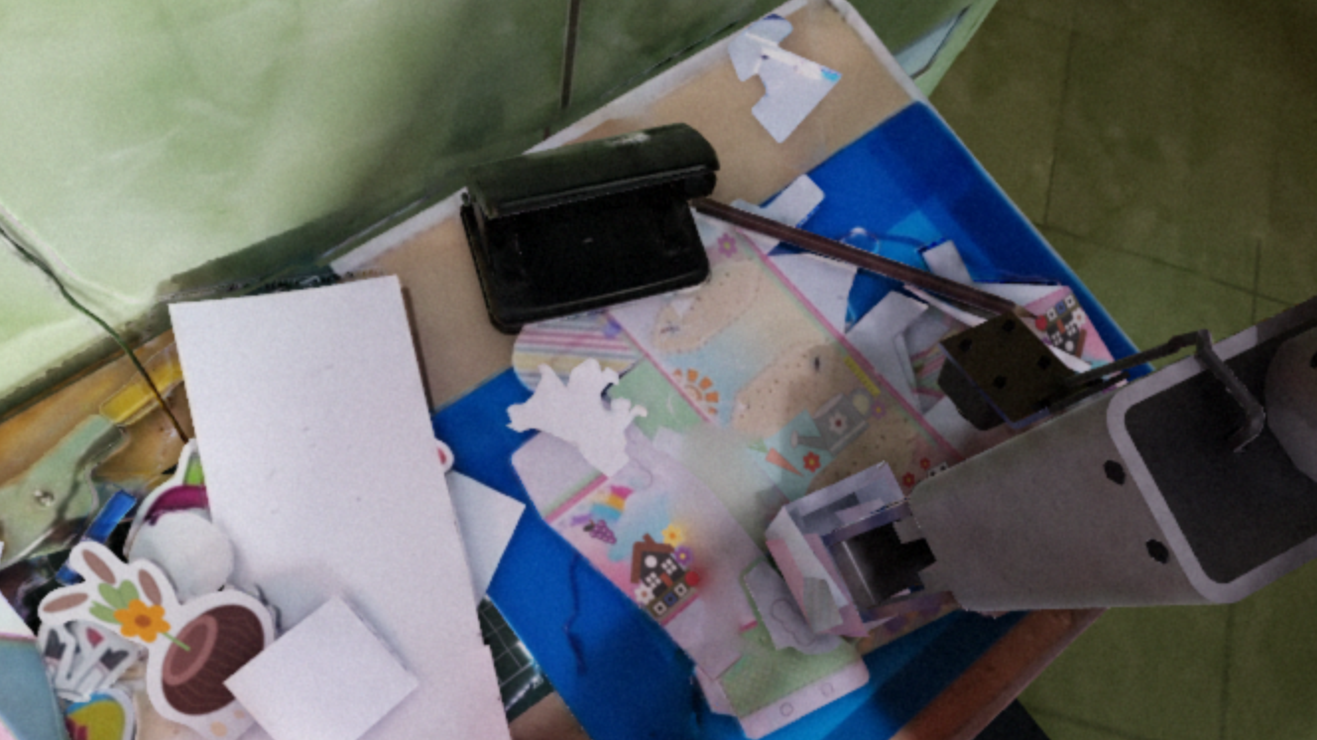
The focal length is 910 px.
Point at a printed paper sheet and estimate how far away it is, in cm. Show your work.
Position in the image: (667, 544)
Edges: (566, 440), (818, 708)
Size in pixels = sqrt((818 - 566)**2 + (708 - 440)**2) = 368 px
True size ~ 16.3 cm
Distance from the camera = focal length * true size / size in pixels = 910 * 16.3 / 368 = 40.3 cm
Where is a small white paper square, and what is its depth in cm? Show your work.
Position in the image: (330, 657)
Edges: (279, 637), (363, 731)
Size in pixels = sqrt((363 - 279)**2 + (731 - 637)**2) = 126 px
True size ~ 4.9 cm
Distance from the camera = focal length * true size / size in pixels = 910 * 4.9 / 126 = 35.4 cm
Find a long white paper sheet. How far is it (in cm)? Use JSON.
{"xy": [320, 435], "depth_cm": 37.7}
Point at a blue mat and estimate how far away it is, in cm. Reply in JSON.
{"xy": [629, 685], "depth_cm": 39.3}
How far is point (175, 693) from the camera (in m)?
0.343
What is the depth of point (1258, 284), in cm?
178.7
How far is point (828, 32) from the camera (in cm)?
49.8
